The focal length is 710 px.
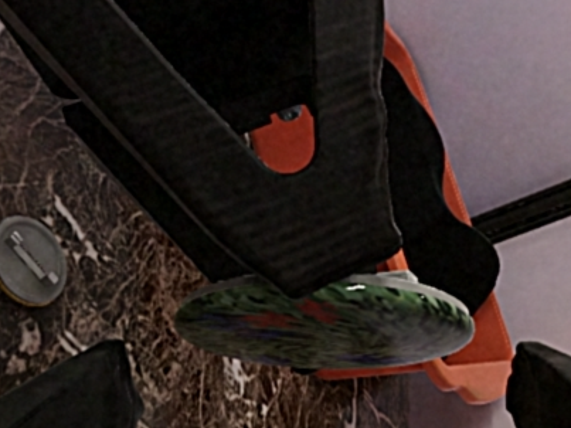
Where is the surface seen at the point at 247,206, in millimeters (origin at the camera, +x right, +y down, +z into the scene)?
(-4, -1, 85)

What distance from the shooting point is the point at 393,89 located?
0.664 meters

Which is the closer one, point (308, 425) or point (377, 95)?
point (377, 95)

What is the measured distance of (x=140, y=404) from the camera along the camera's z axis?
0.362 ft

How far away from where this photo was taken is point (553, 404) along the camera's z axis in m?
0.085

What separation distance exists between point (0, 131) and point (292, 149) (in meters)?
0.249

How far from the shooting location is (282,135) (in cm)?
57.3

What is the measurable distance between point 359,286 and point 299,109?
8.5cm

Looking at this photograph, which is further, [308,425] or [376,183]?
[308,425]

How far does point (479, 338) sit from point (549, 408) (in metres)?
0.644

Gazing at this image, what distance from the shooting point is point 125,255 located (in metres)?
0.409

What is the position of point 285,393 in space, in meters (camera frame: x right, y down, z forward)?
(0.001, 0.125, 0.503)

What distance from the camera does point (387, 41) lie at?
0.751 meters

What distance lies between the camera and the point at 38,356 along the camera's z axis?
0.331m

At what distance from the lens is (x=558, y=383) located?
3.26 inches

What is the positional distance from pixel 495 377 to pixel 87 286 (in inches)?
14.37

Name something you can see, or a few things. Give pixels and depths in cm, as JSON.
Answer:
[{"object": "round badge", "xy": [41, 279], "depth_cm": 34.2}, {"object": "brooch", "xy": [364, 339], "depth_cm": 9.8}]

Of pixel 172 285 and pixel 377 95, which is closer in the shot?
pixel 377 95
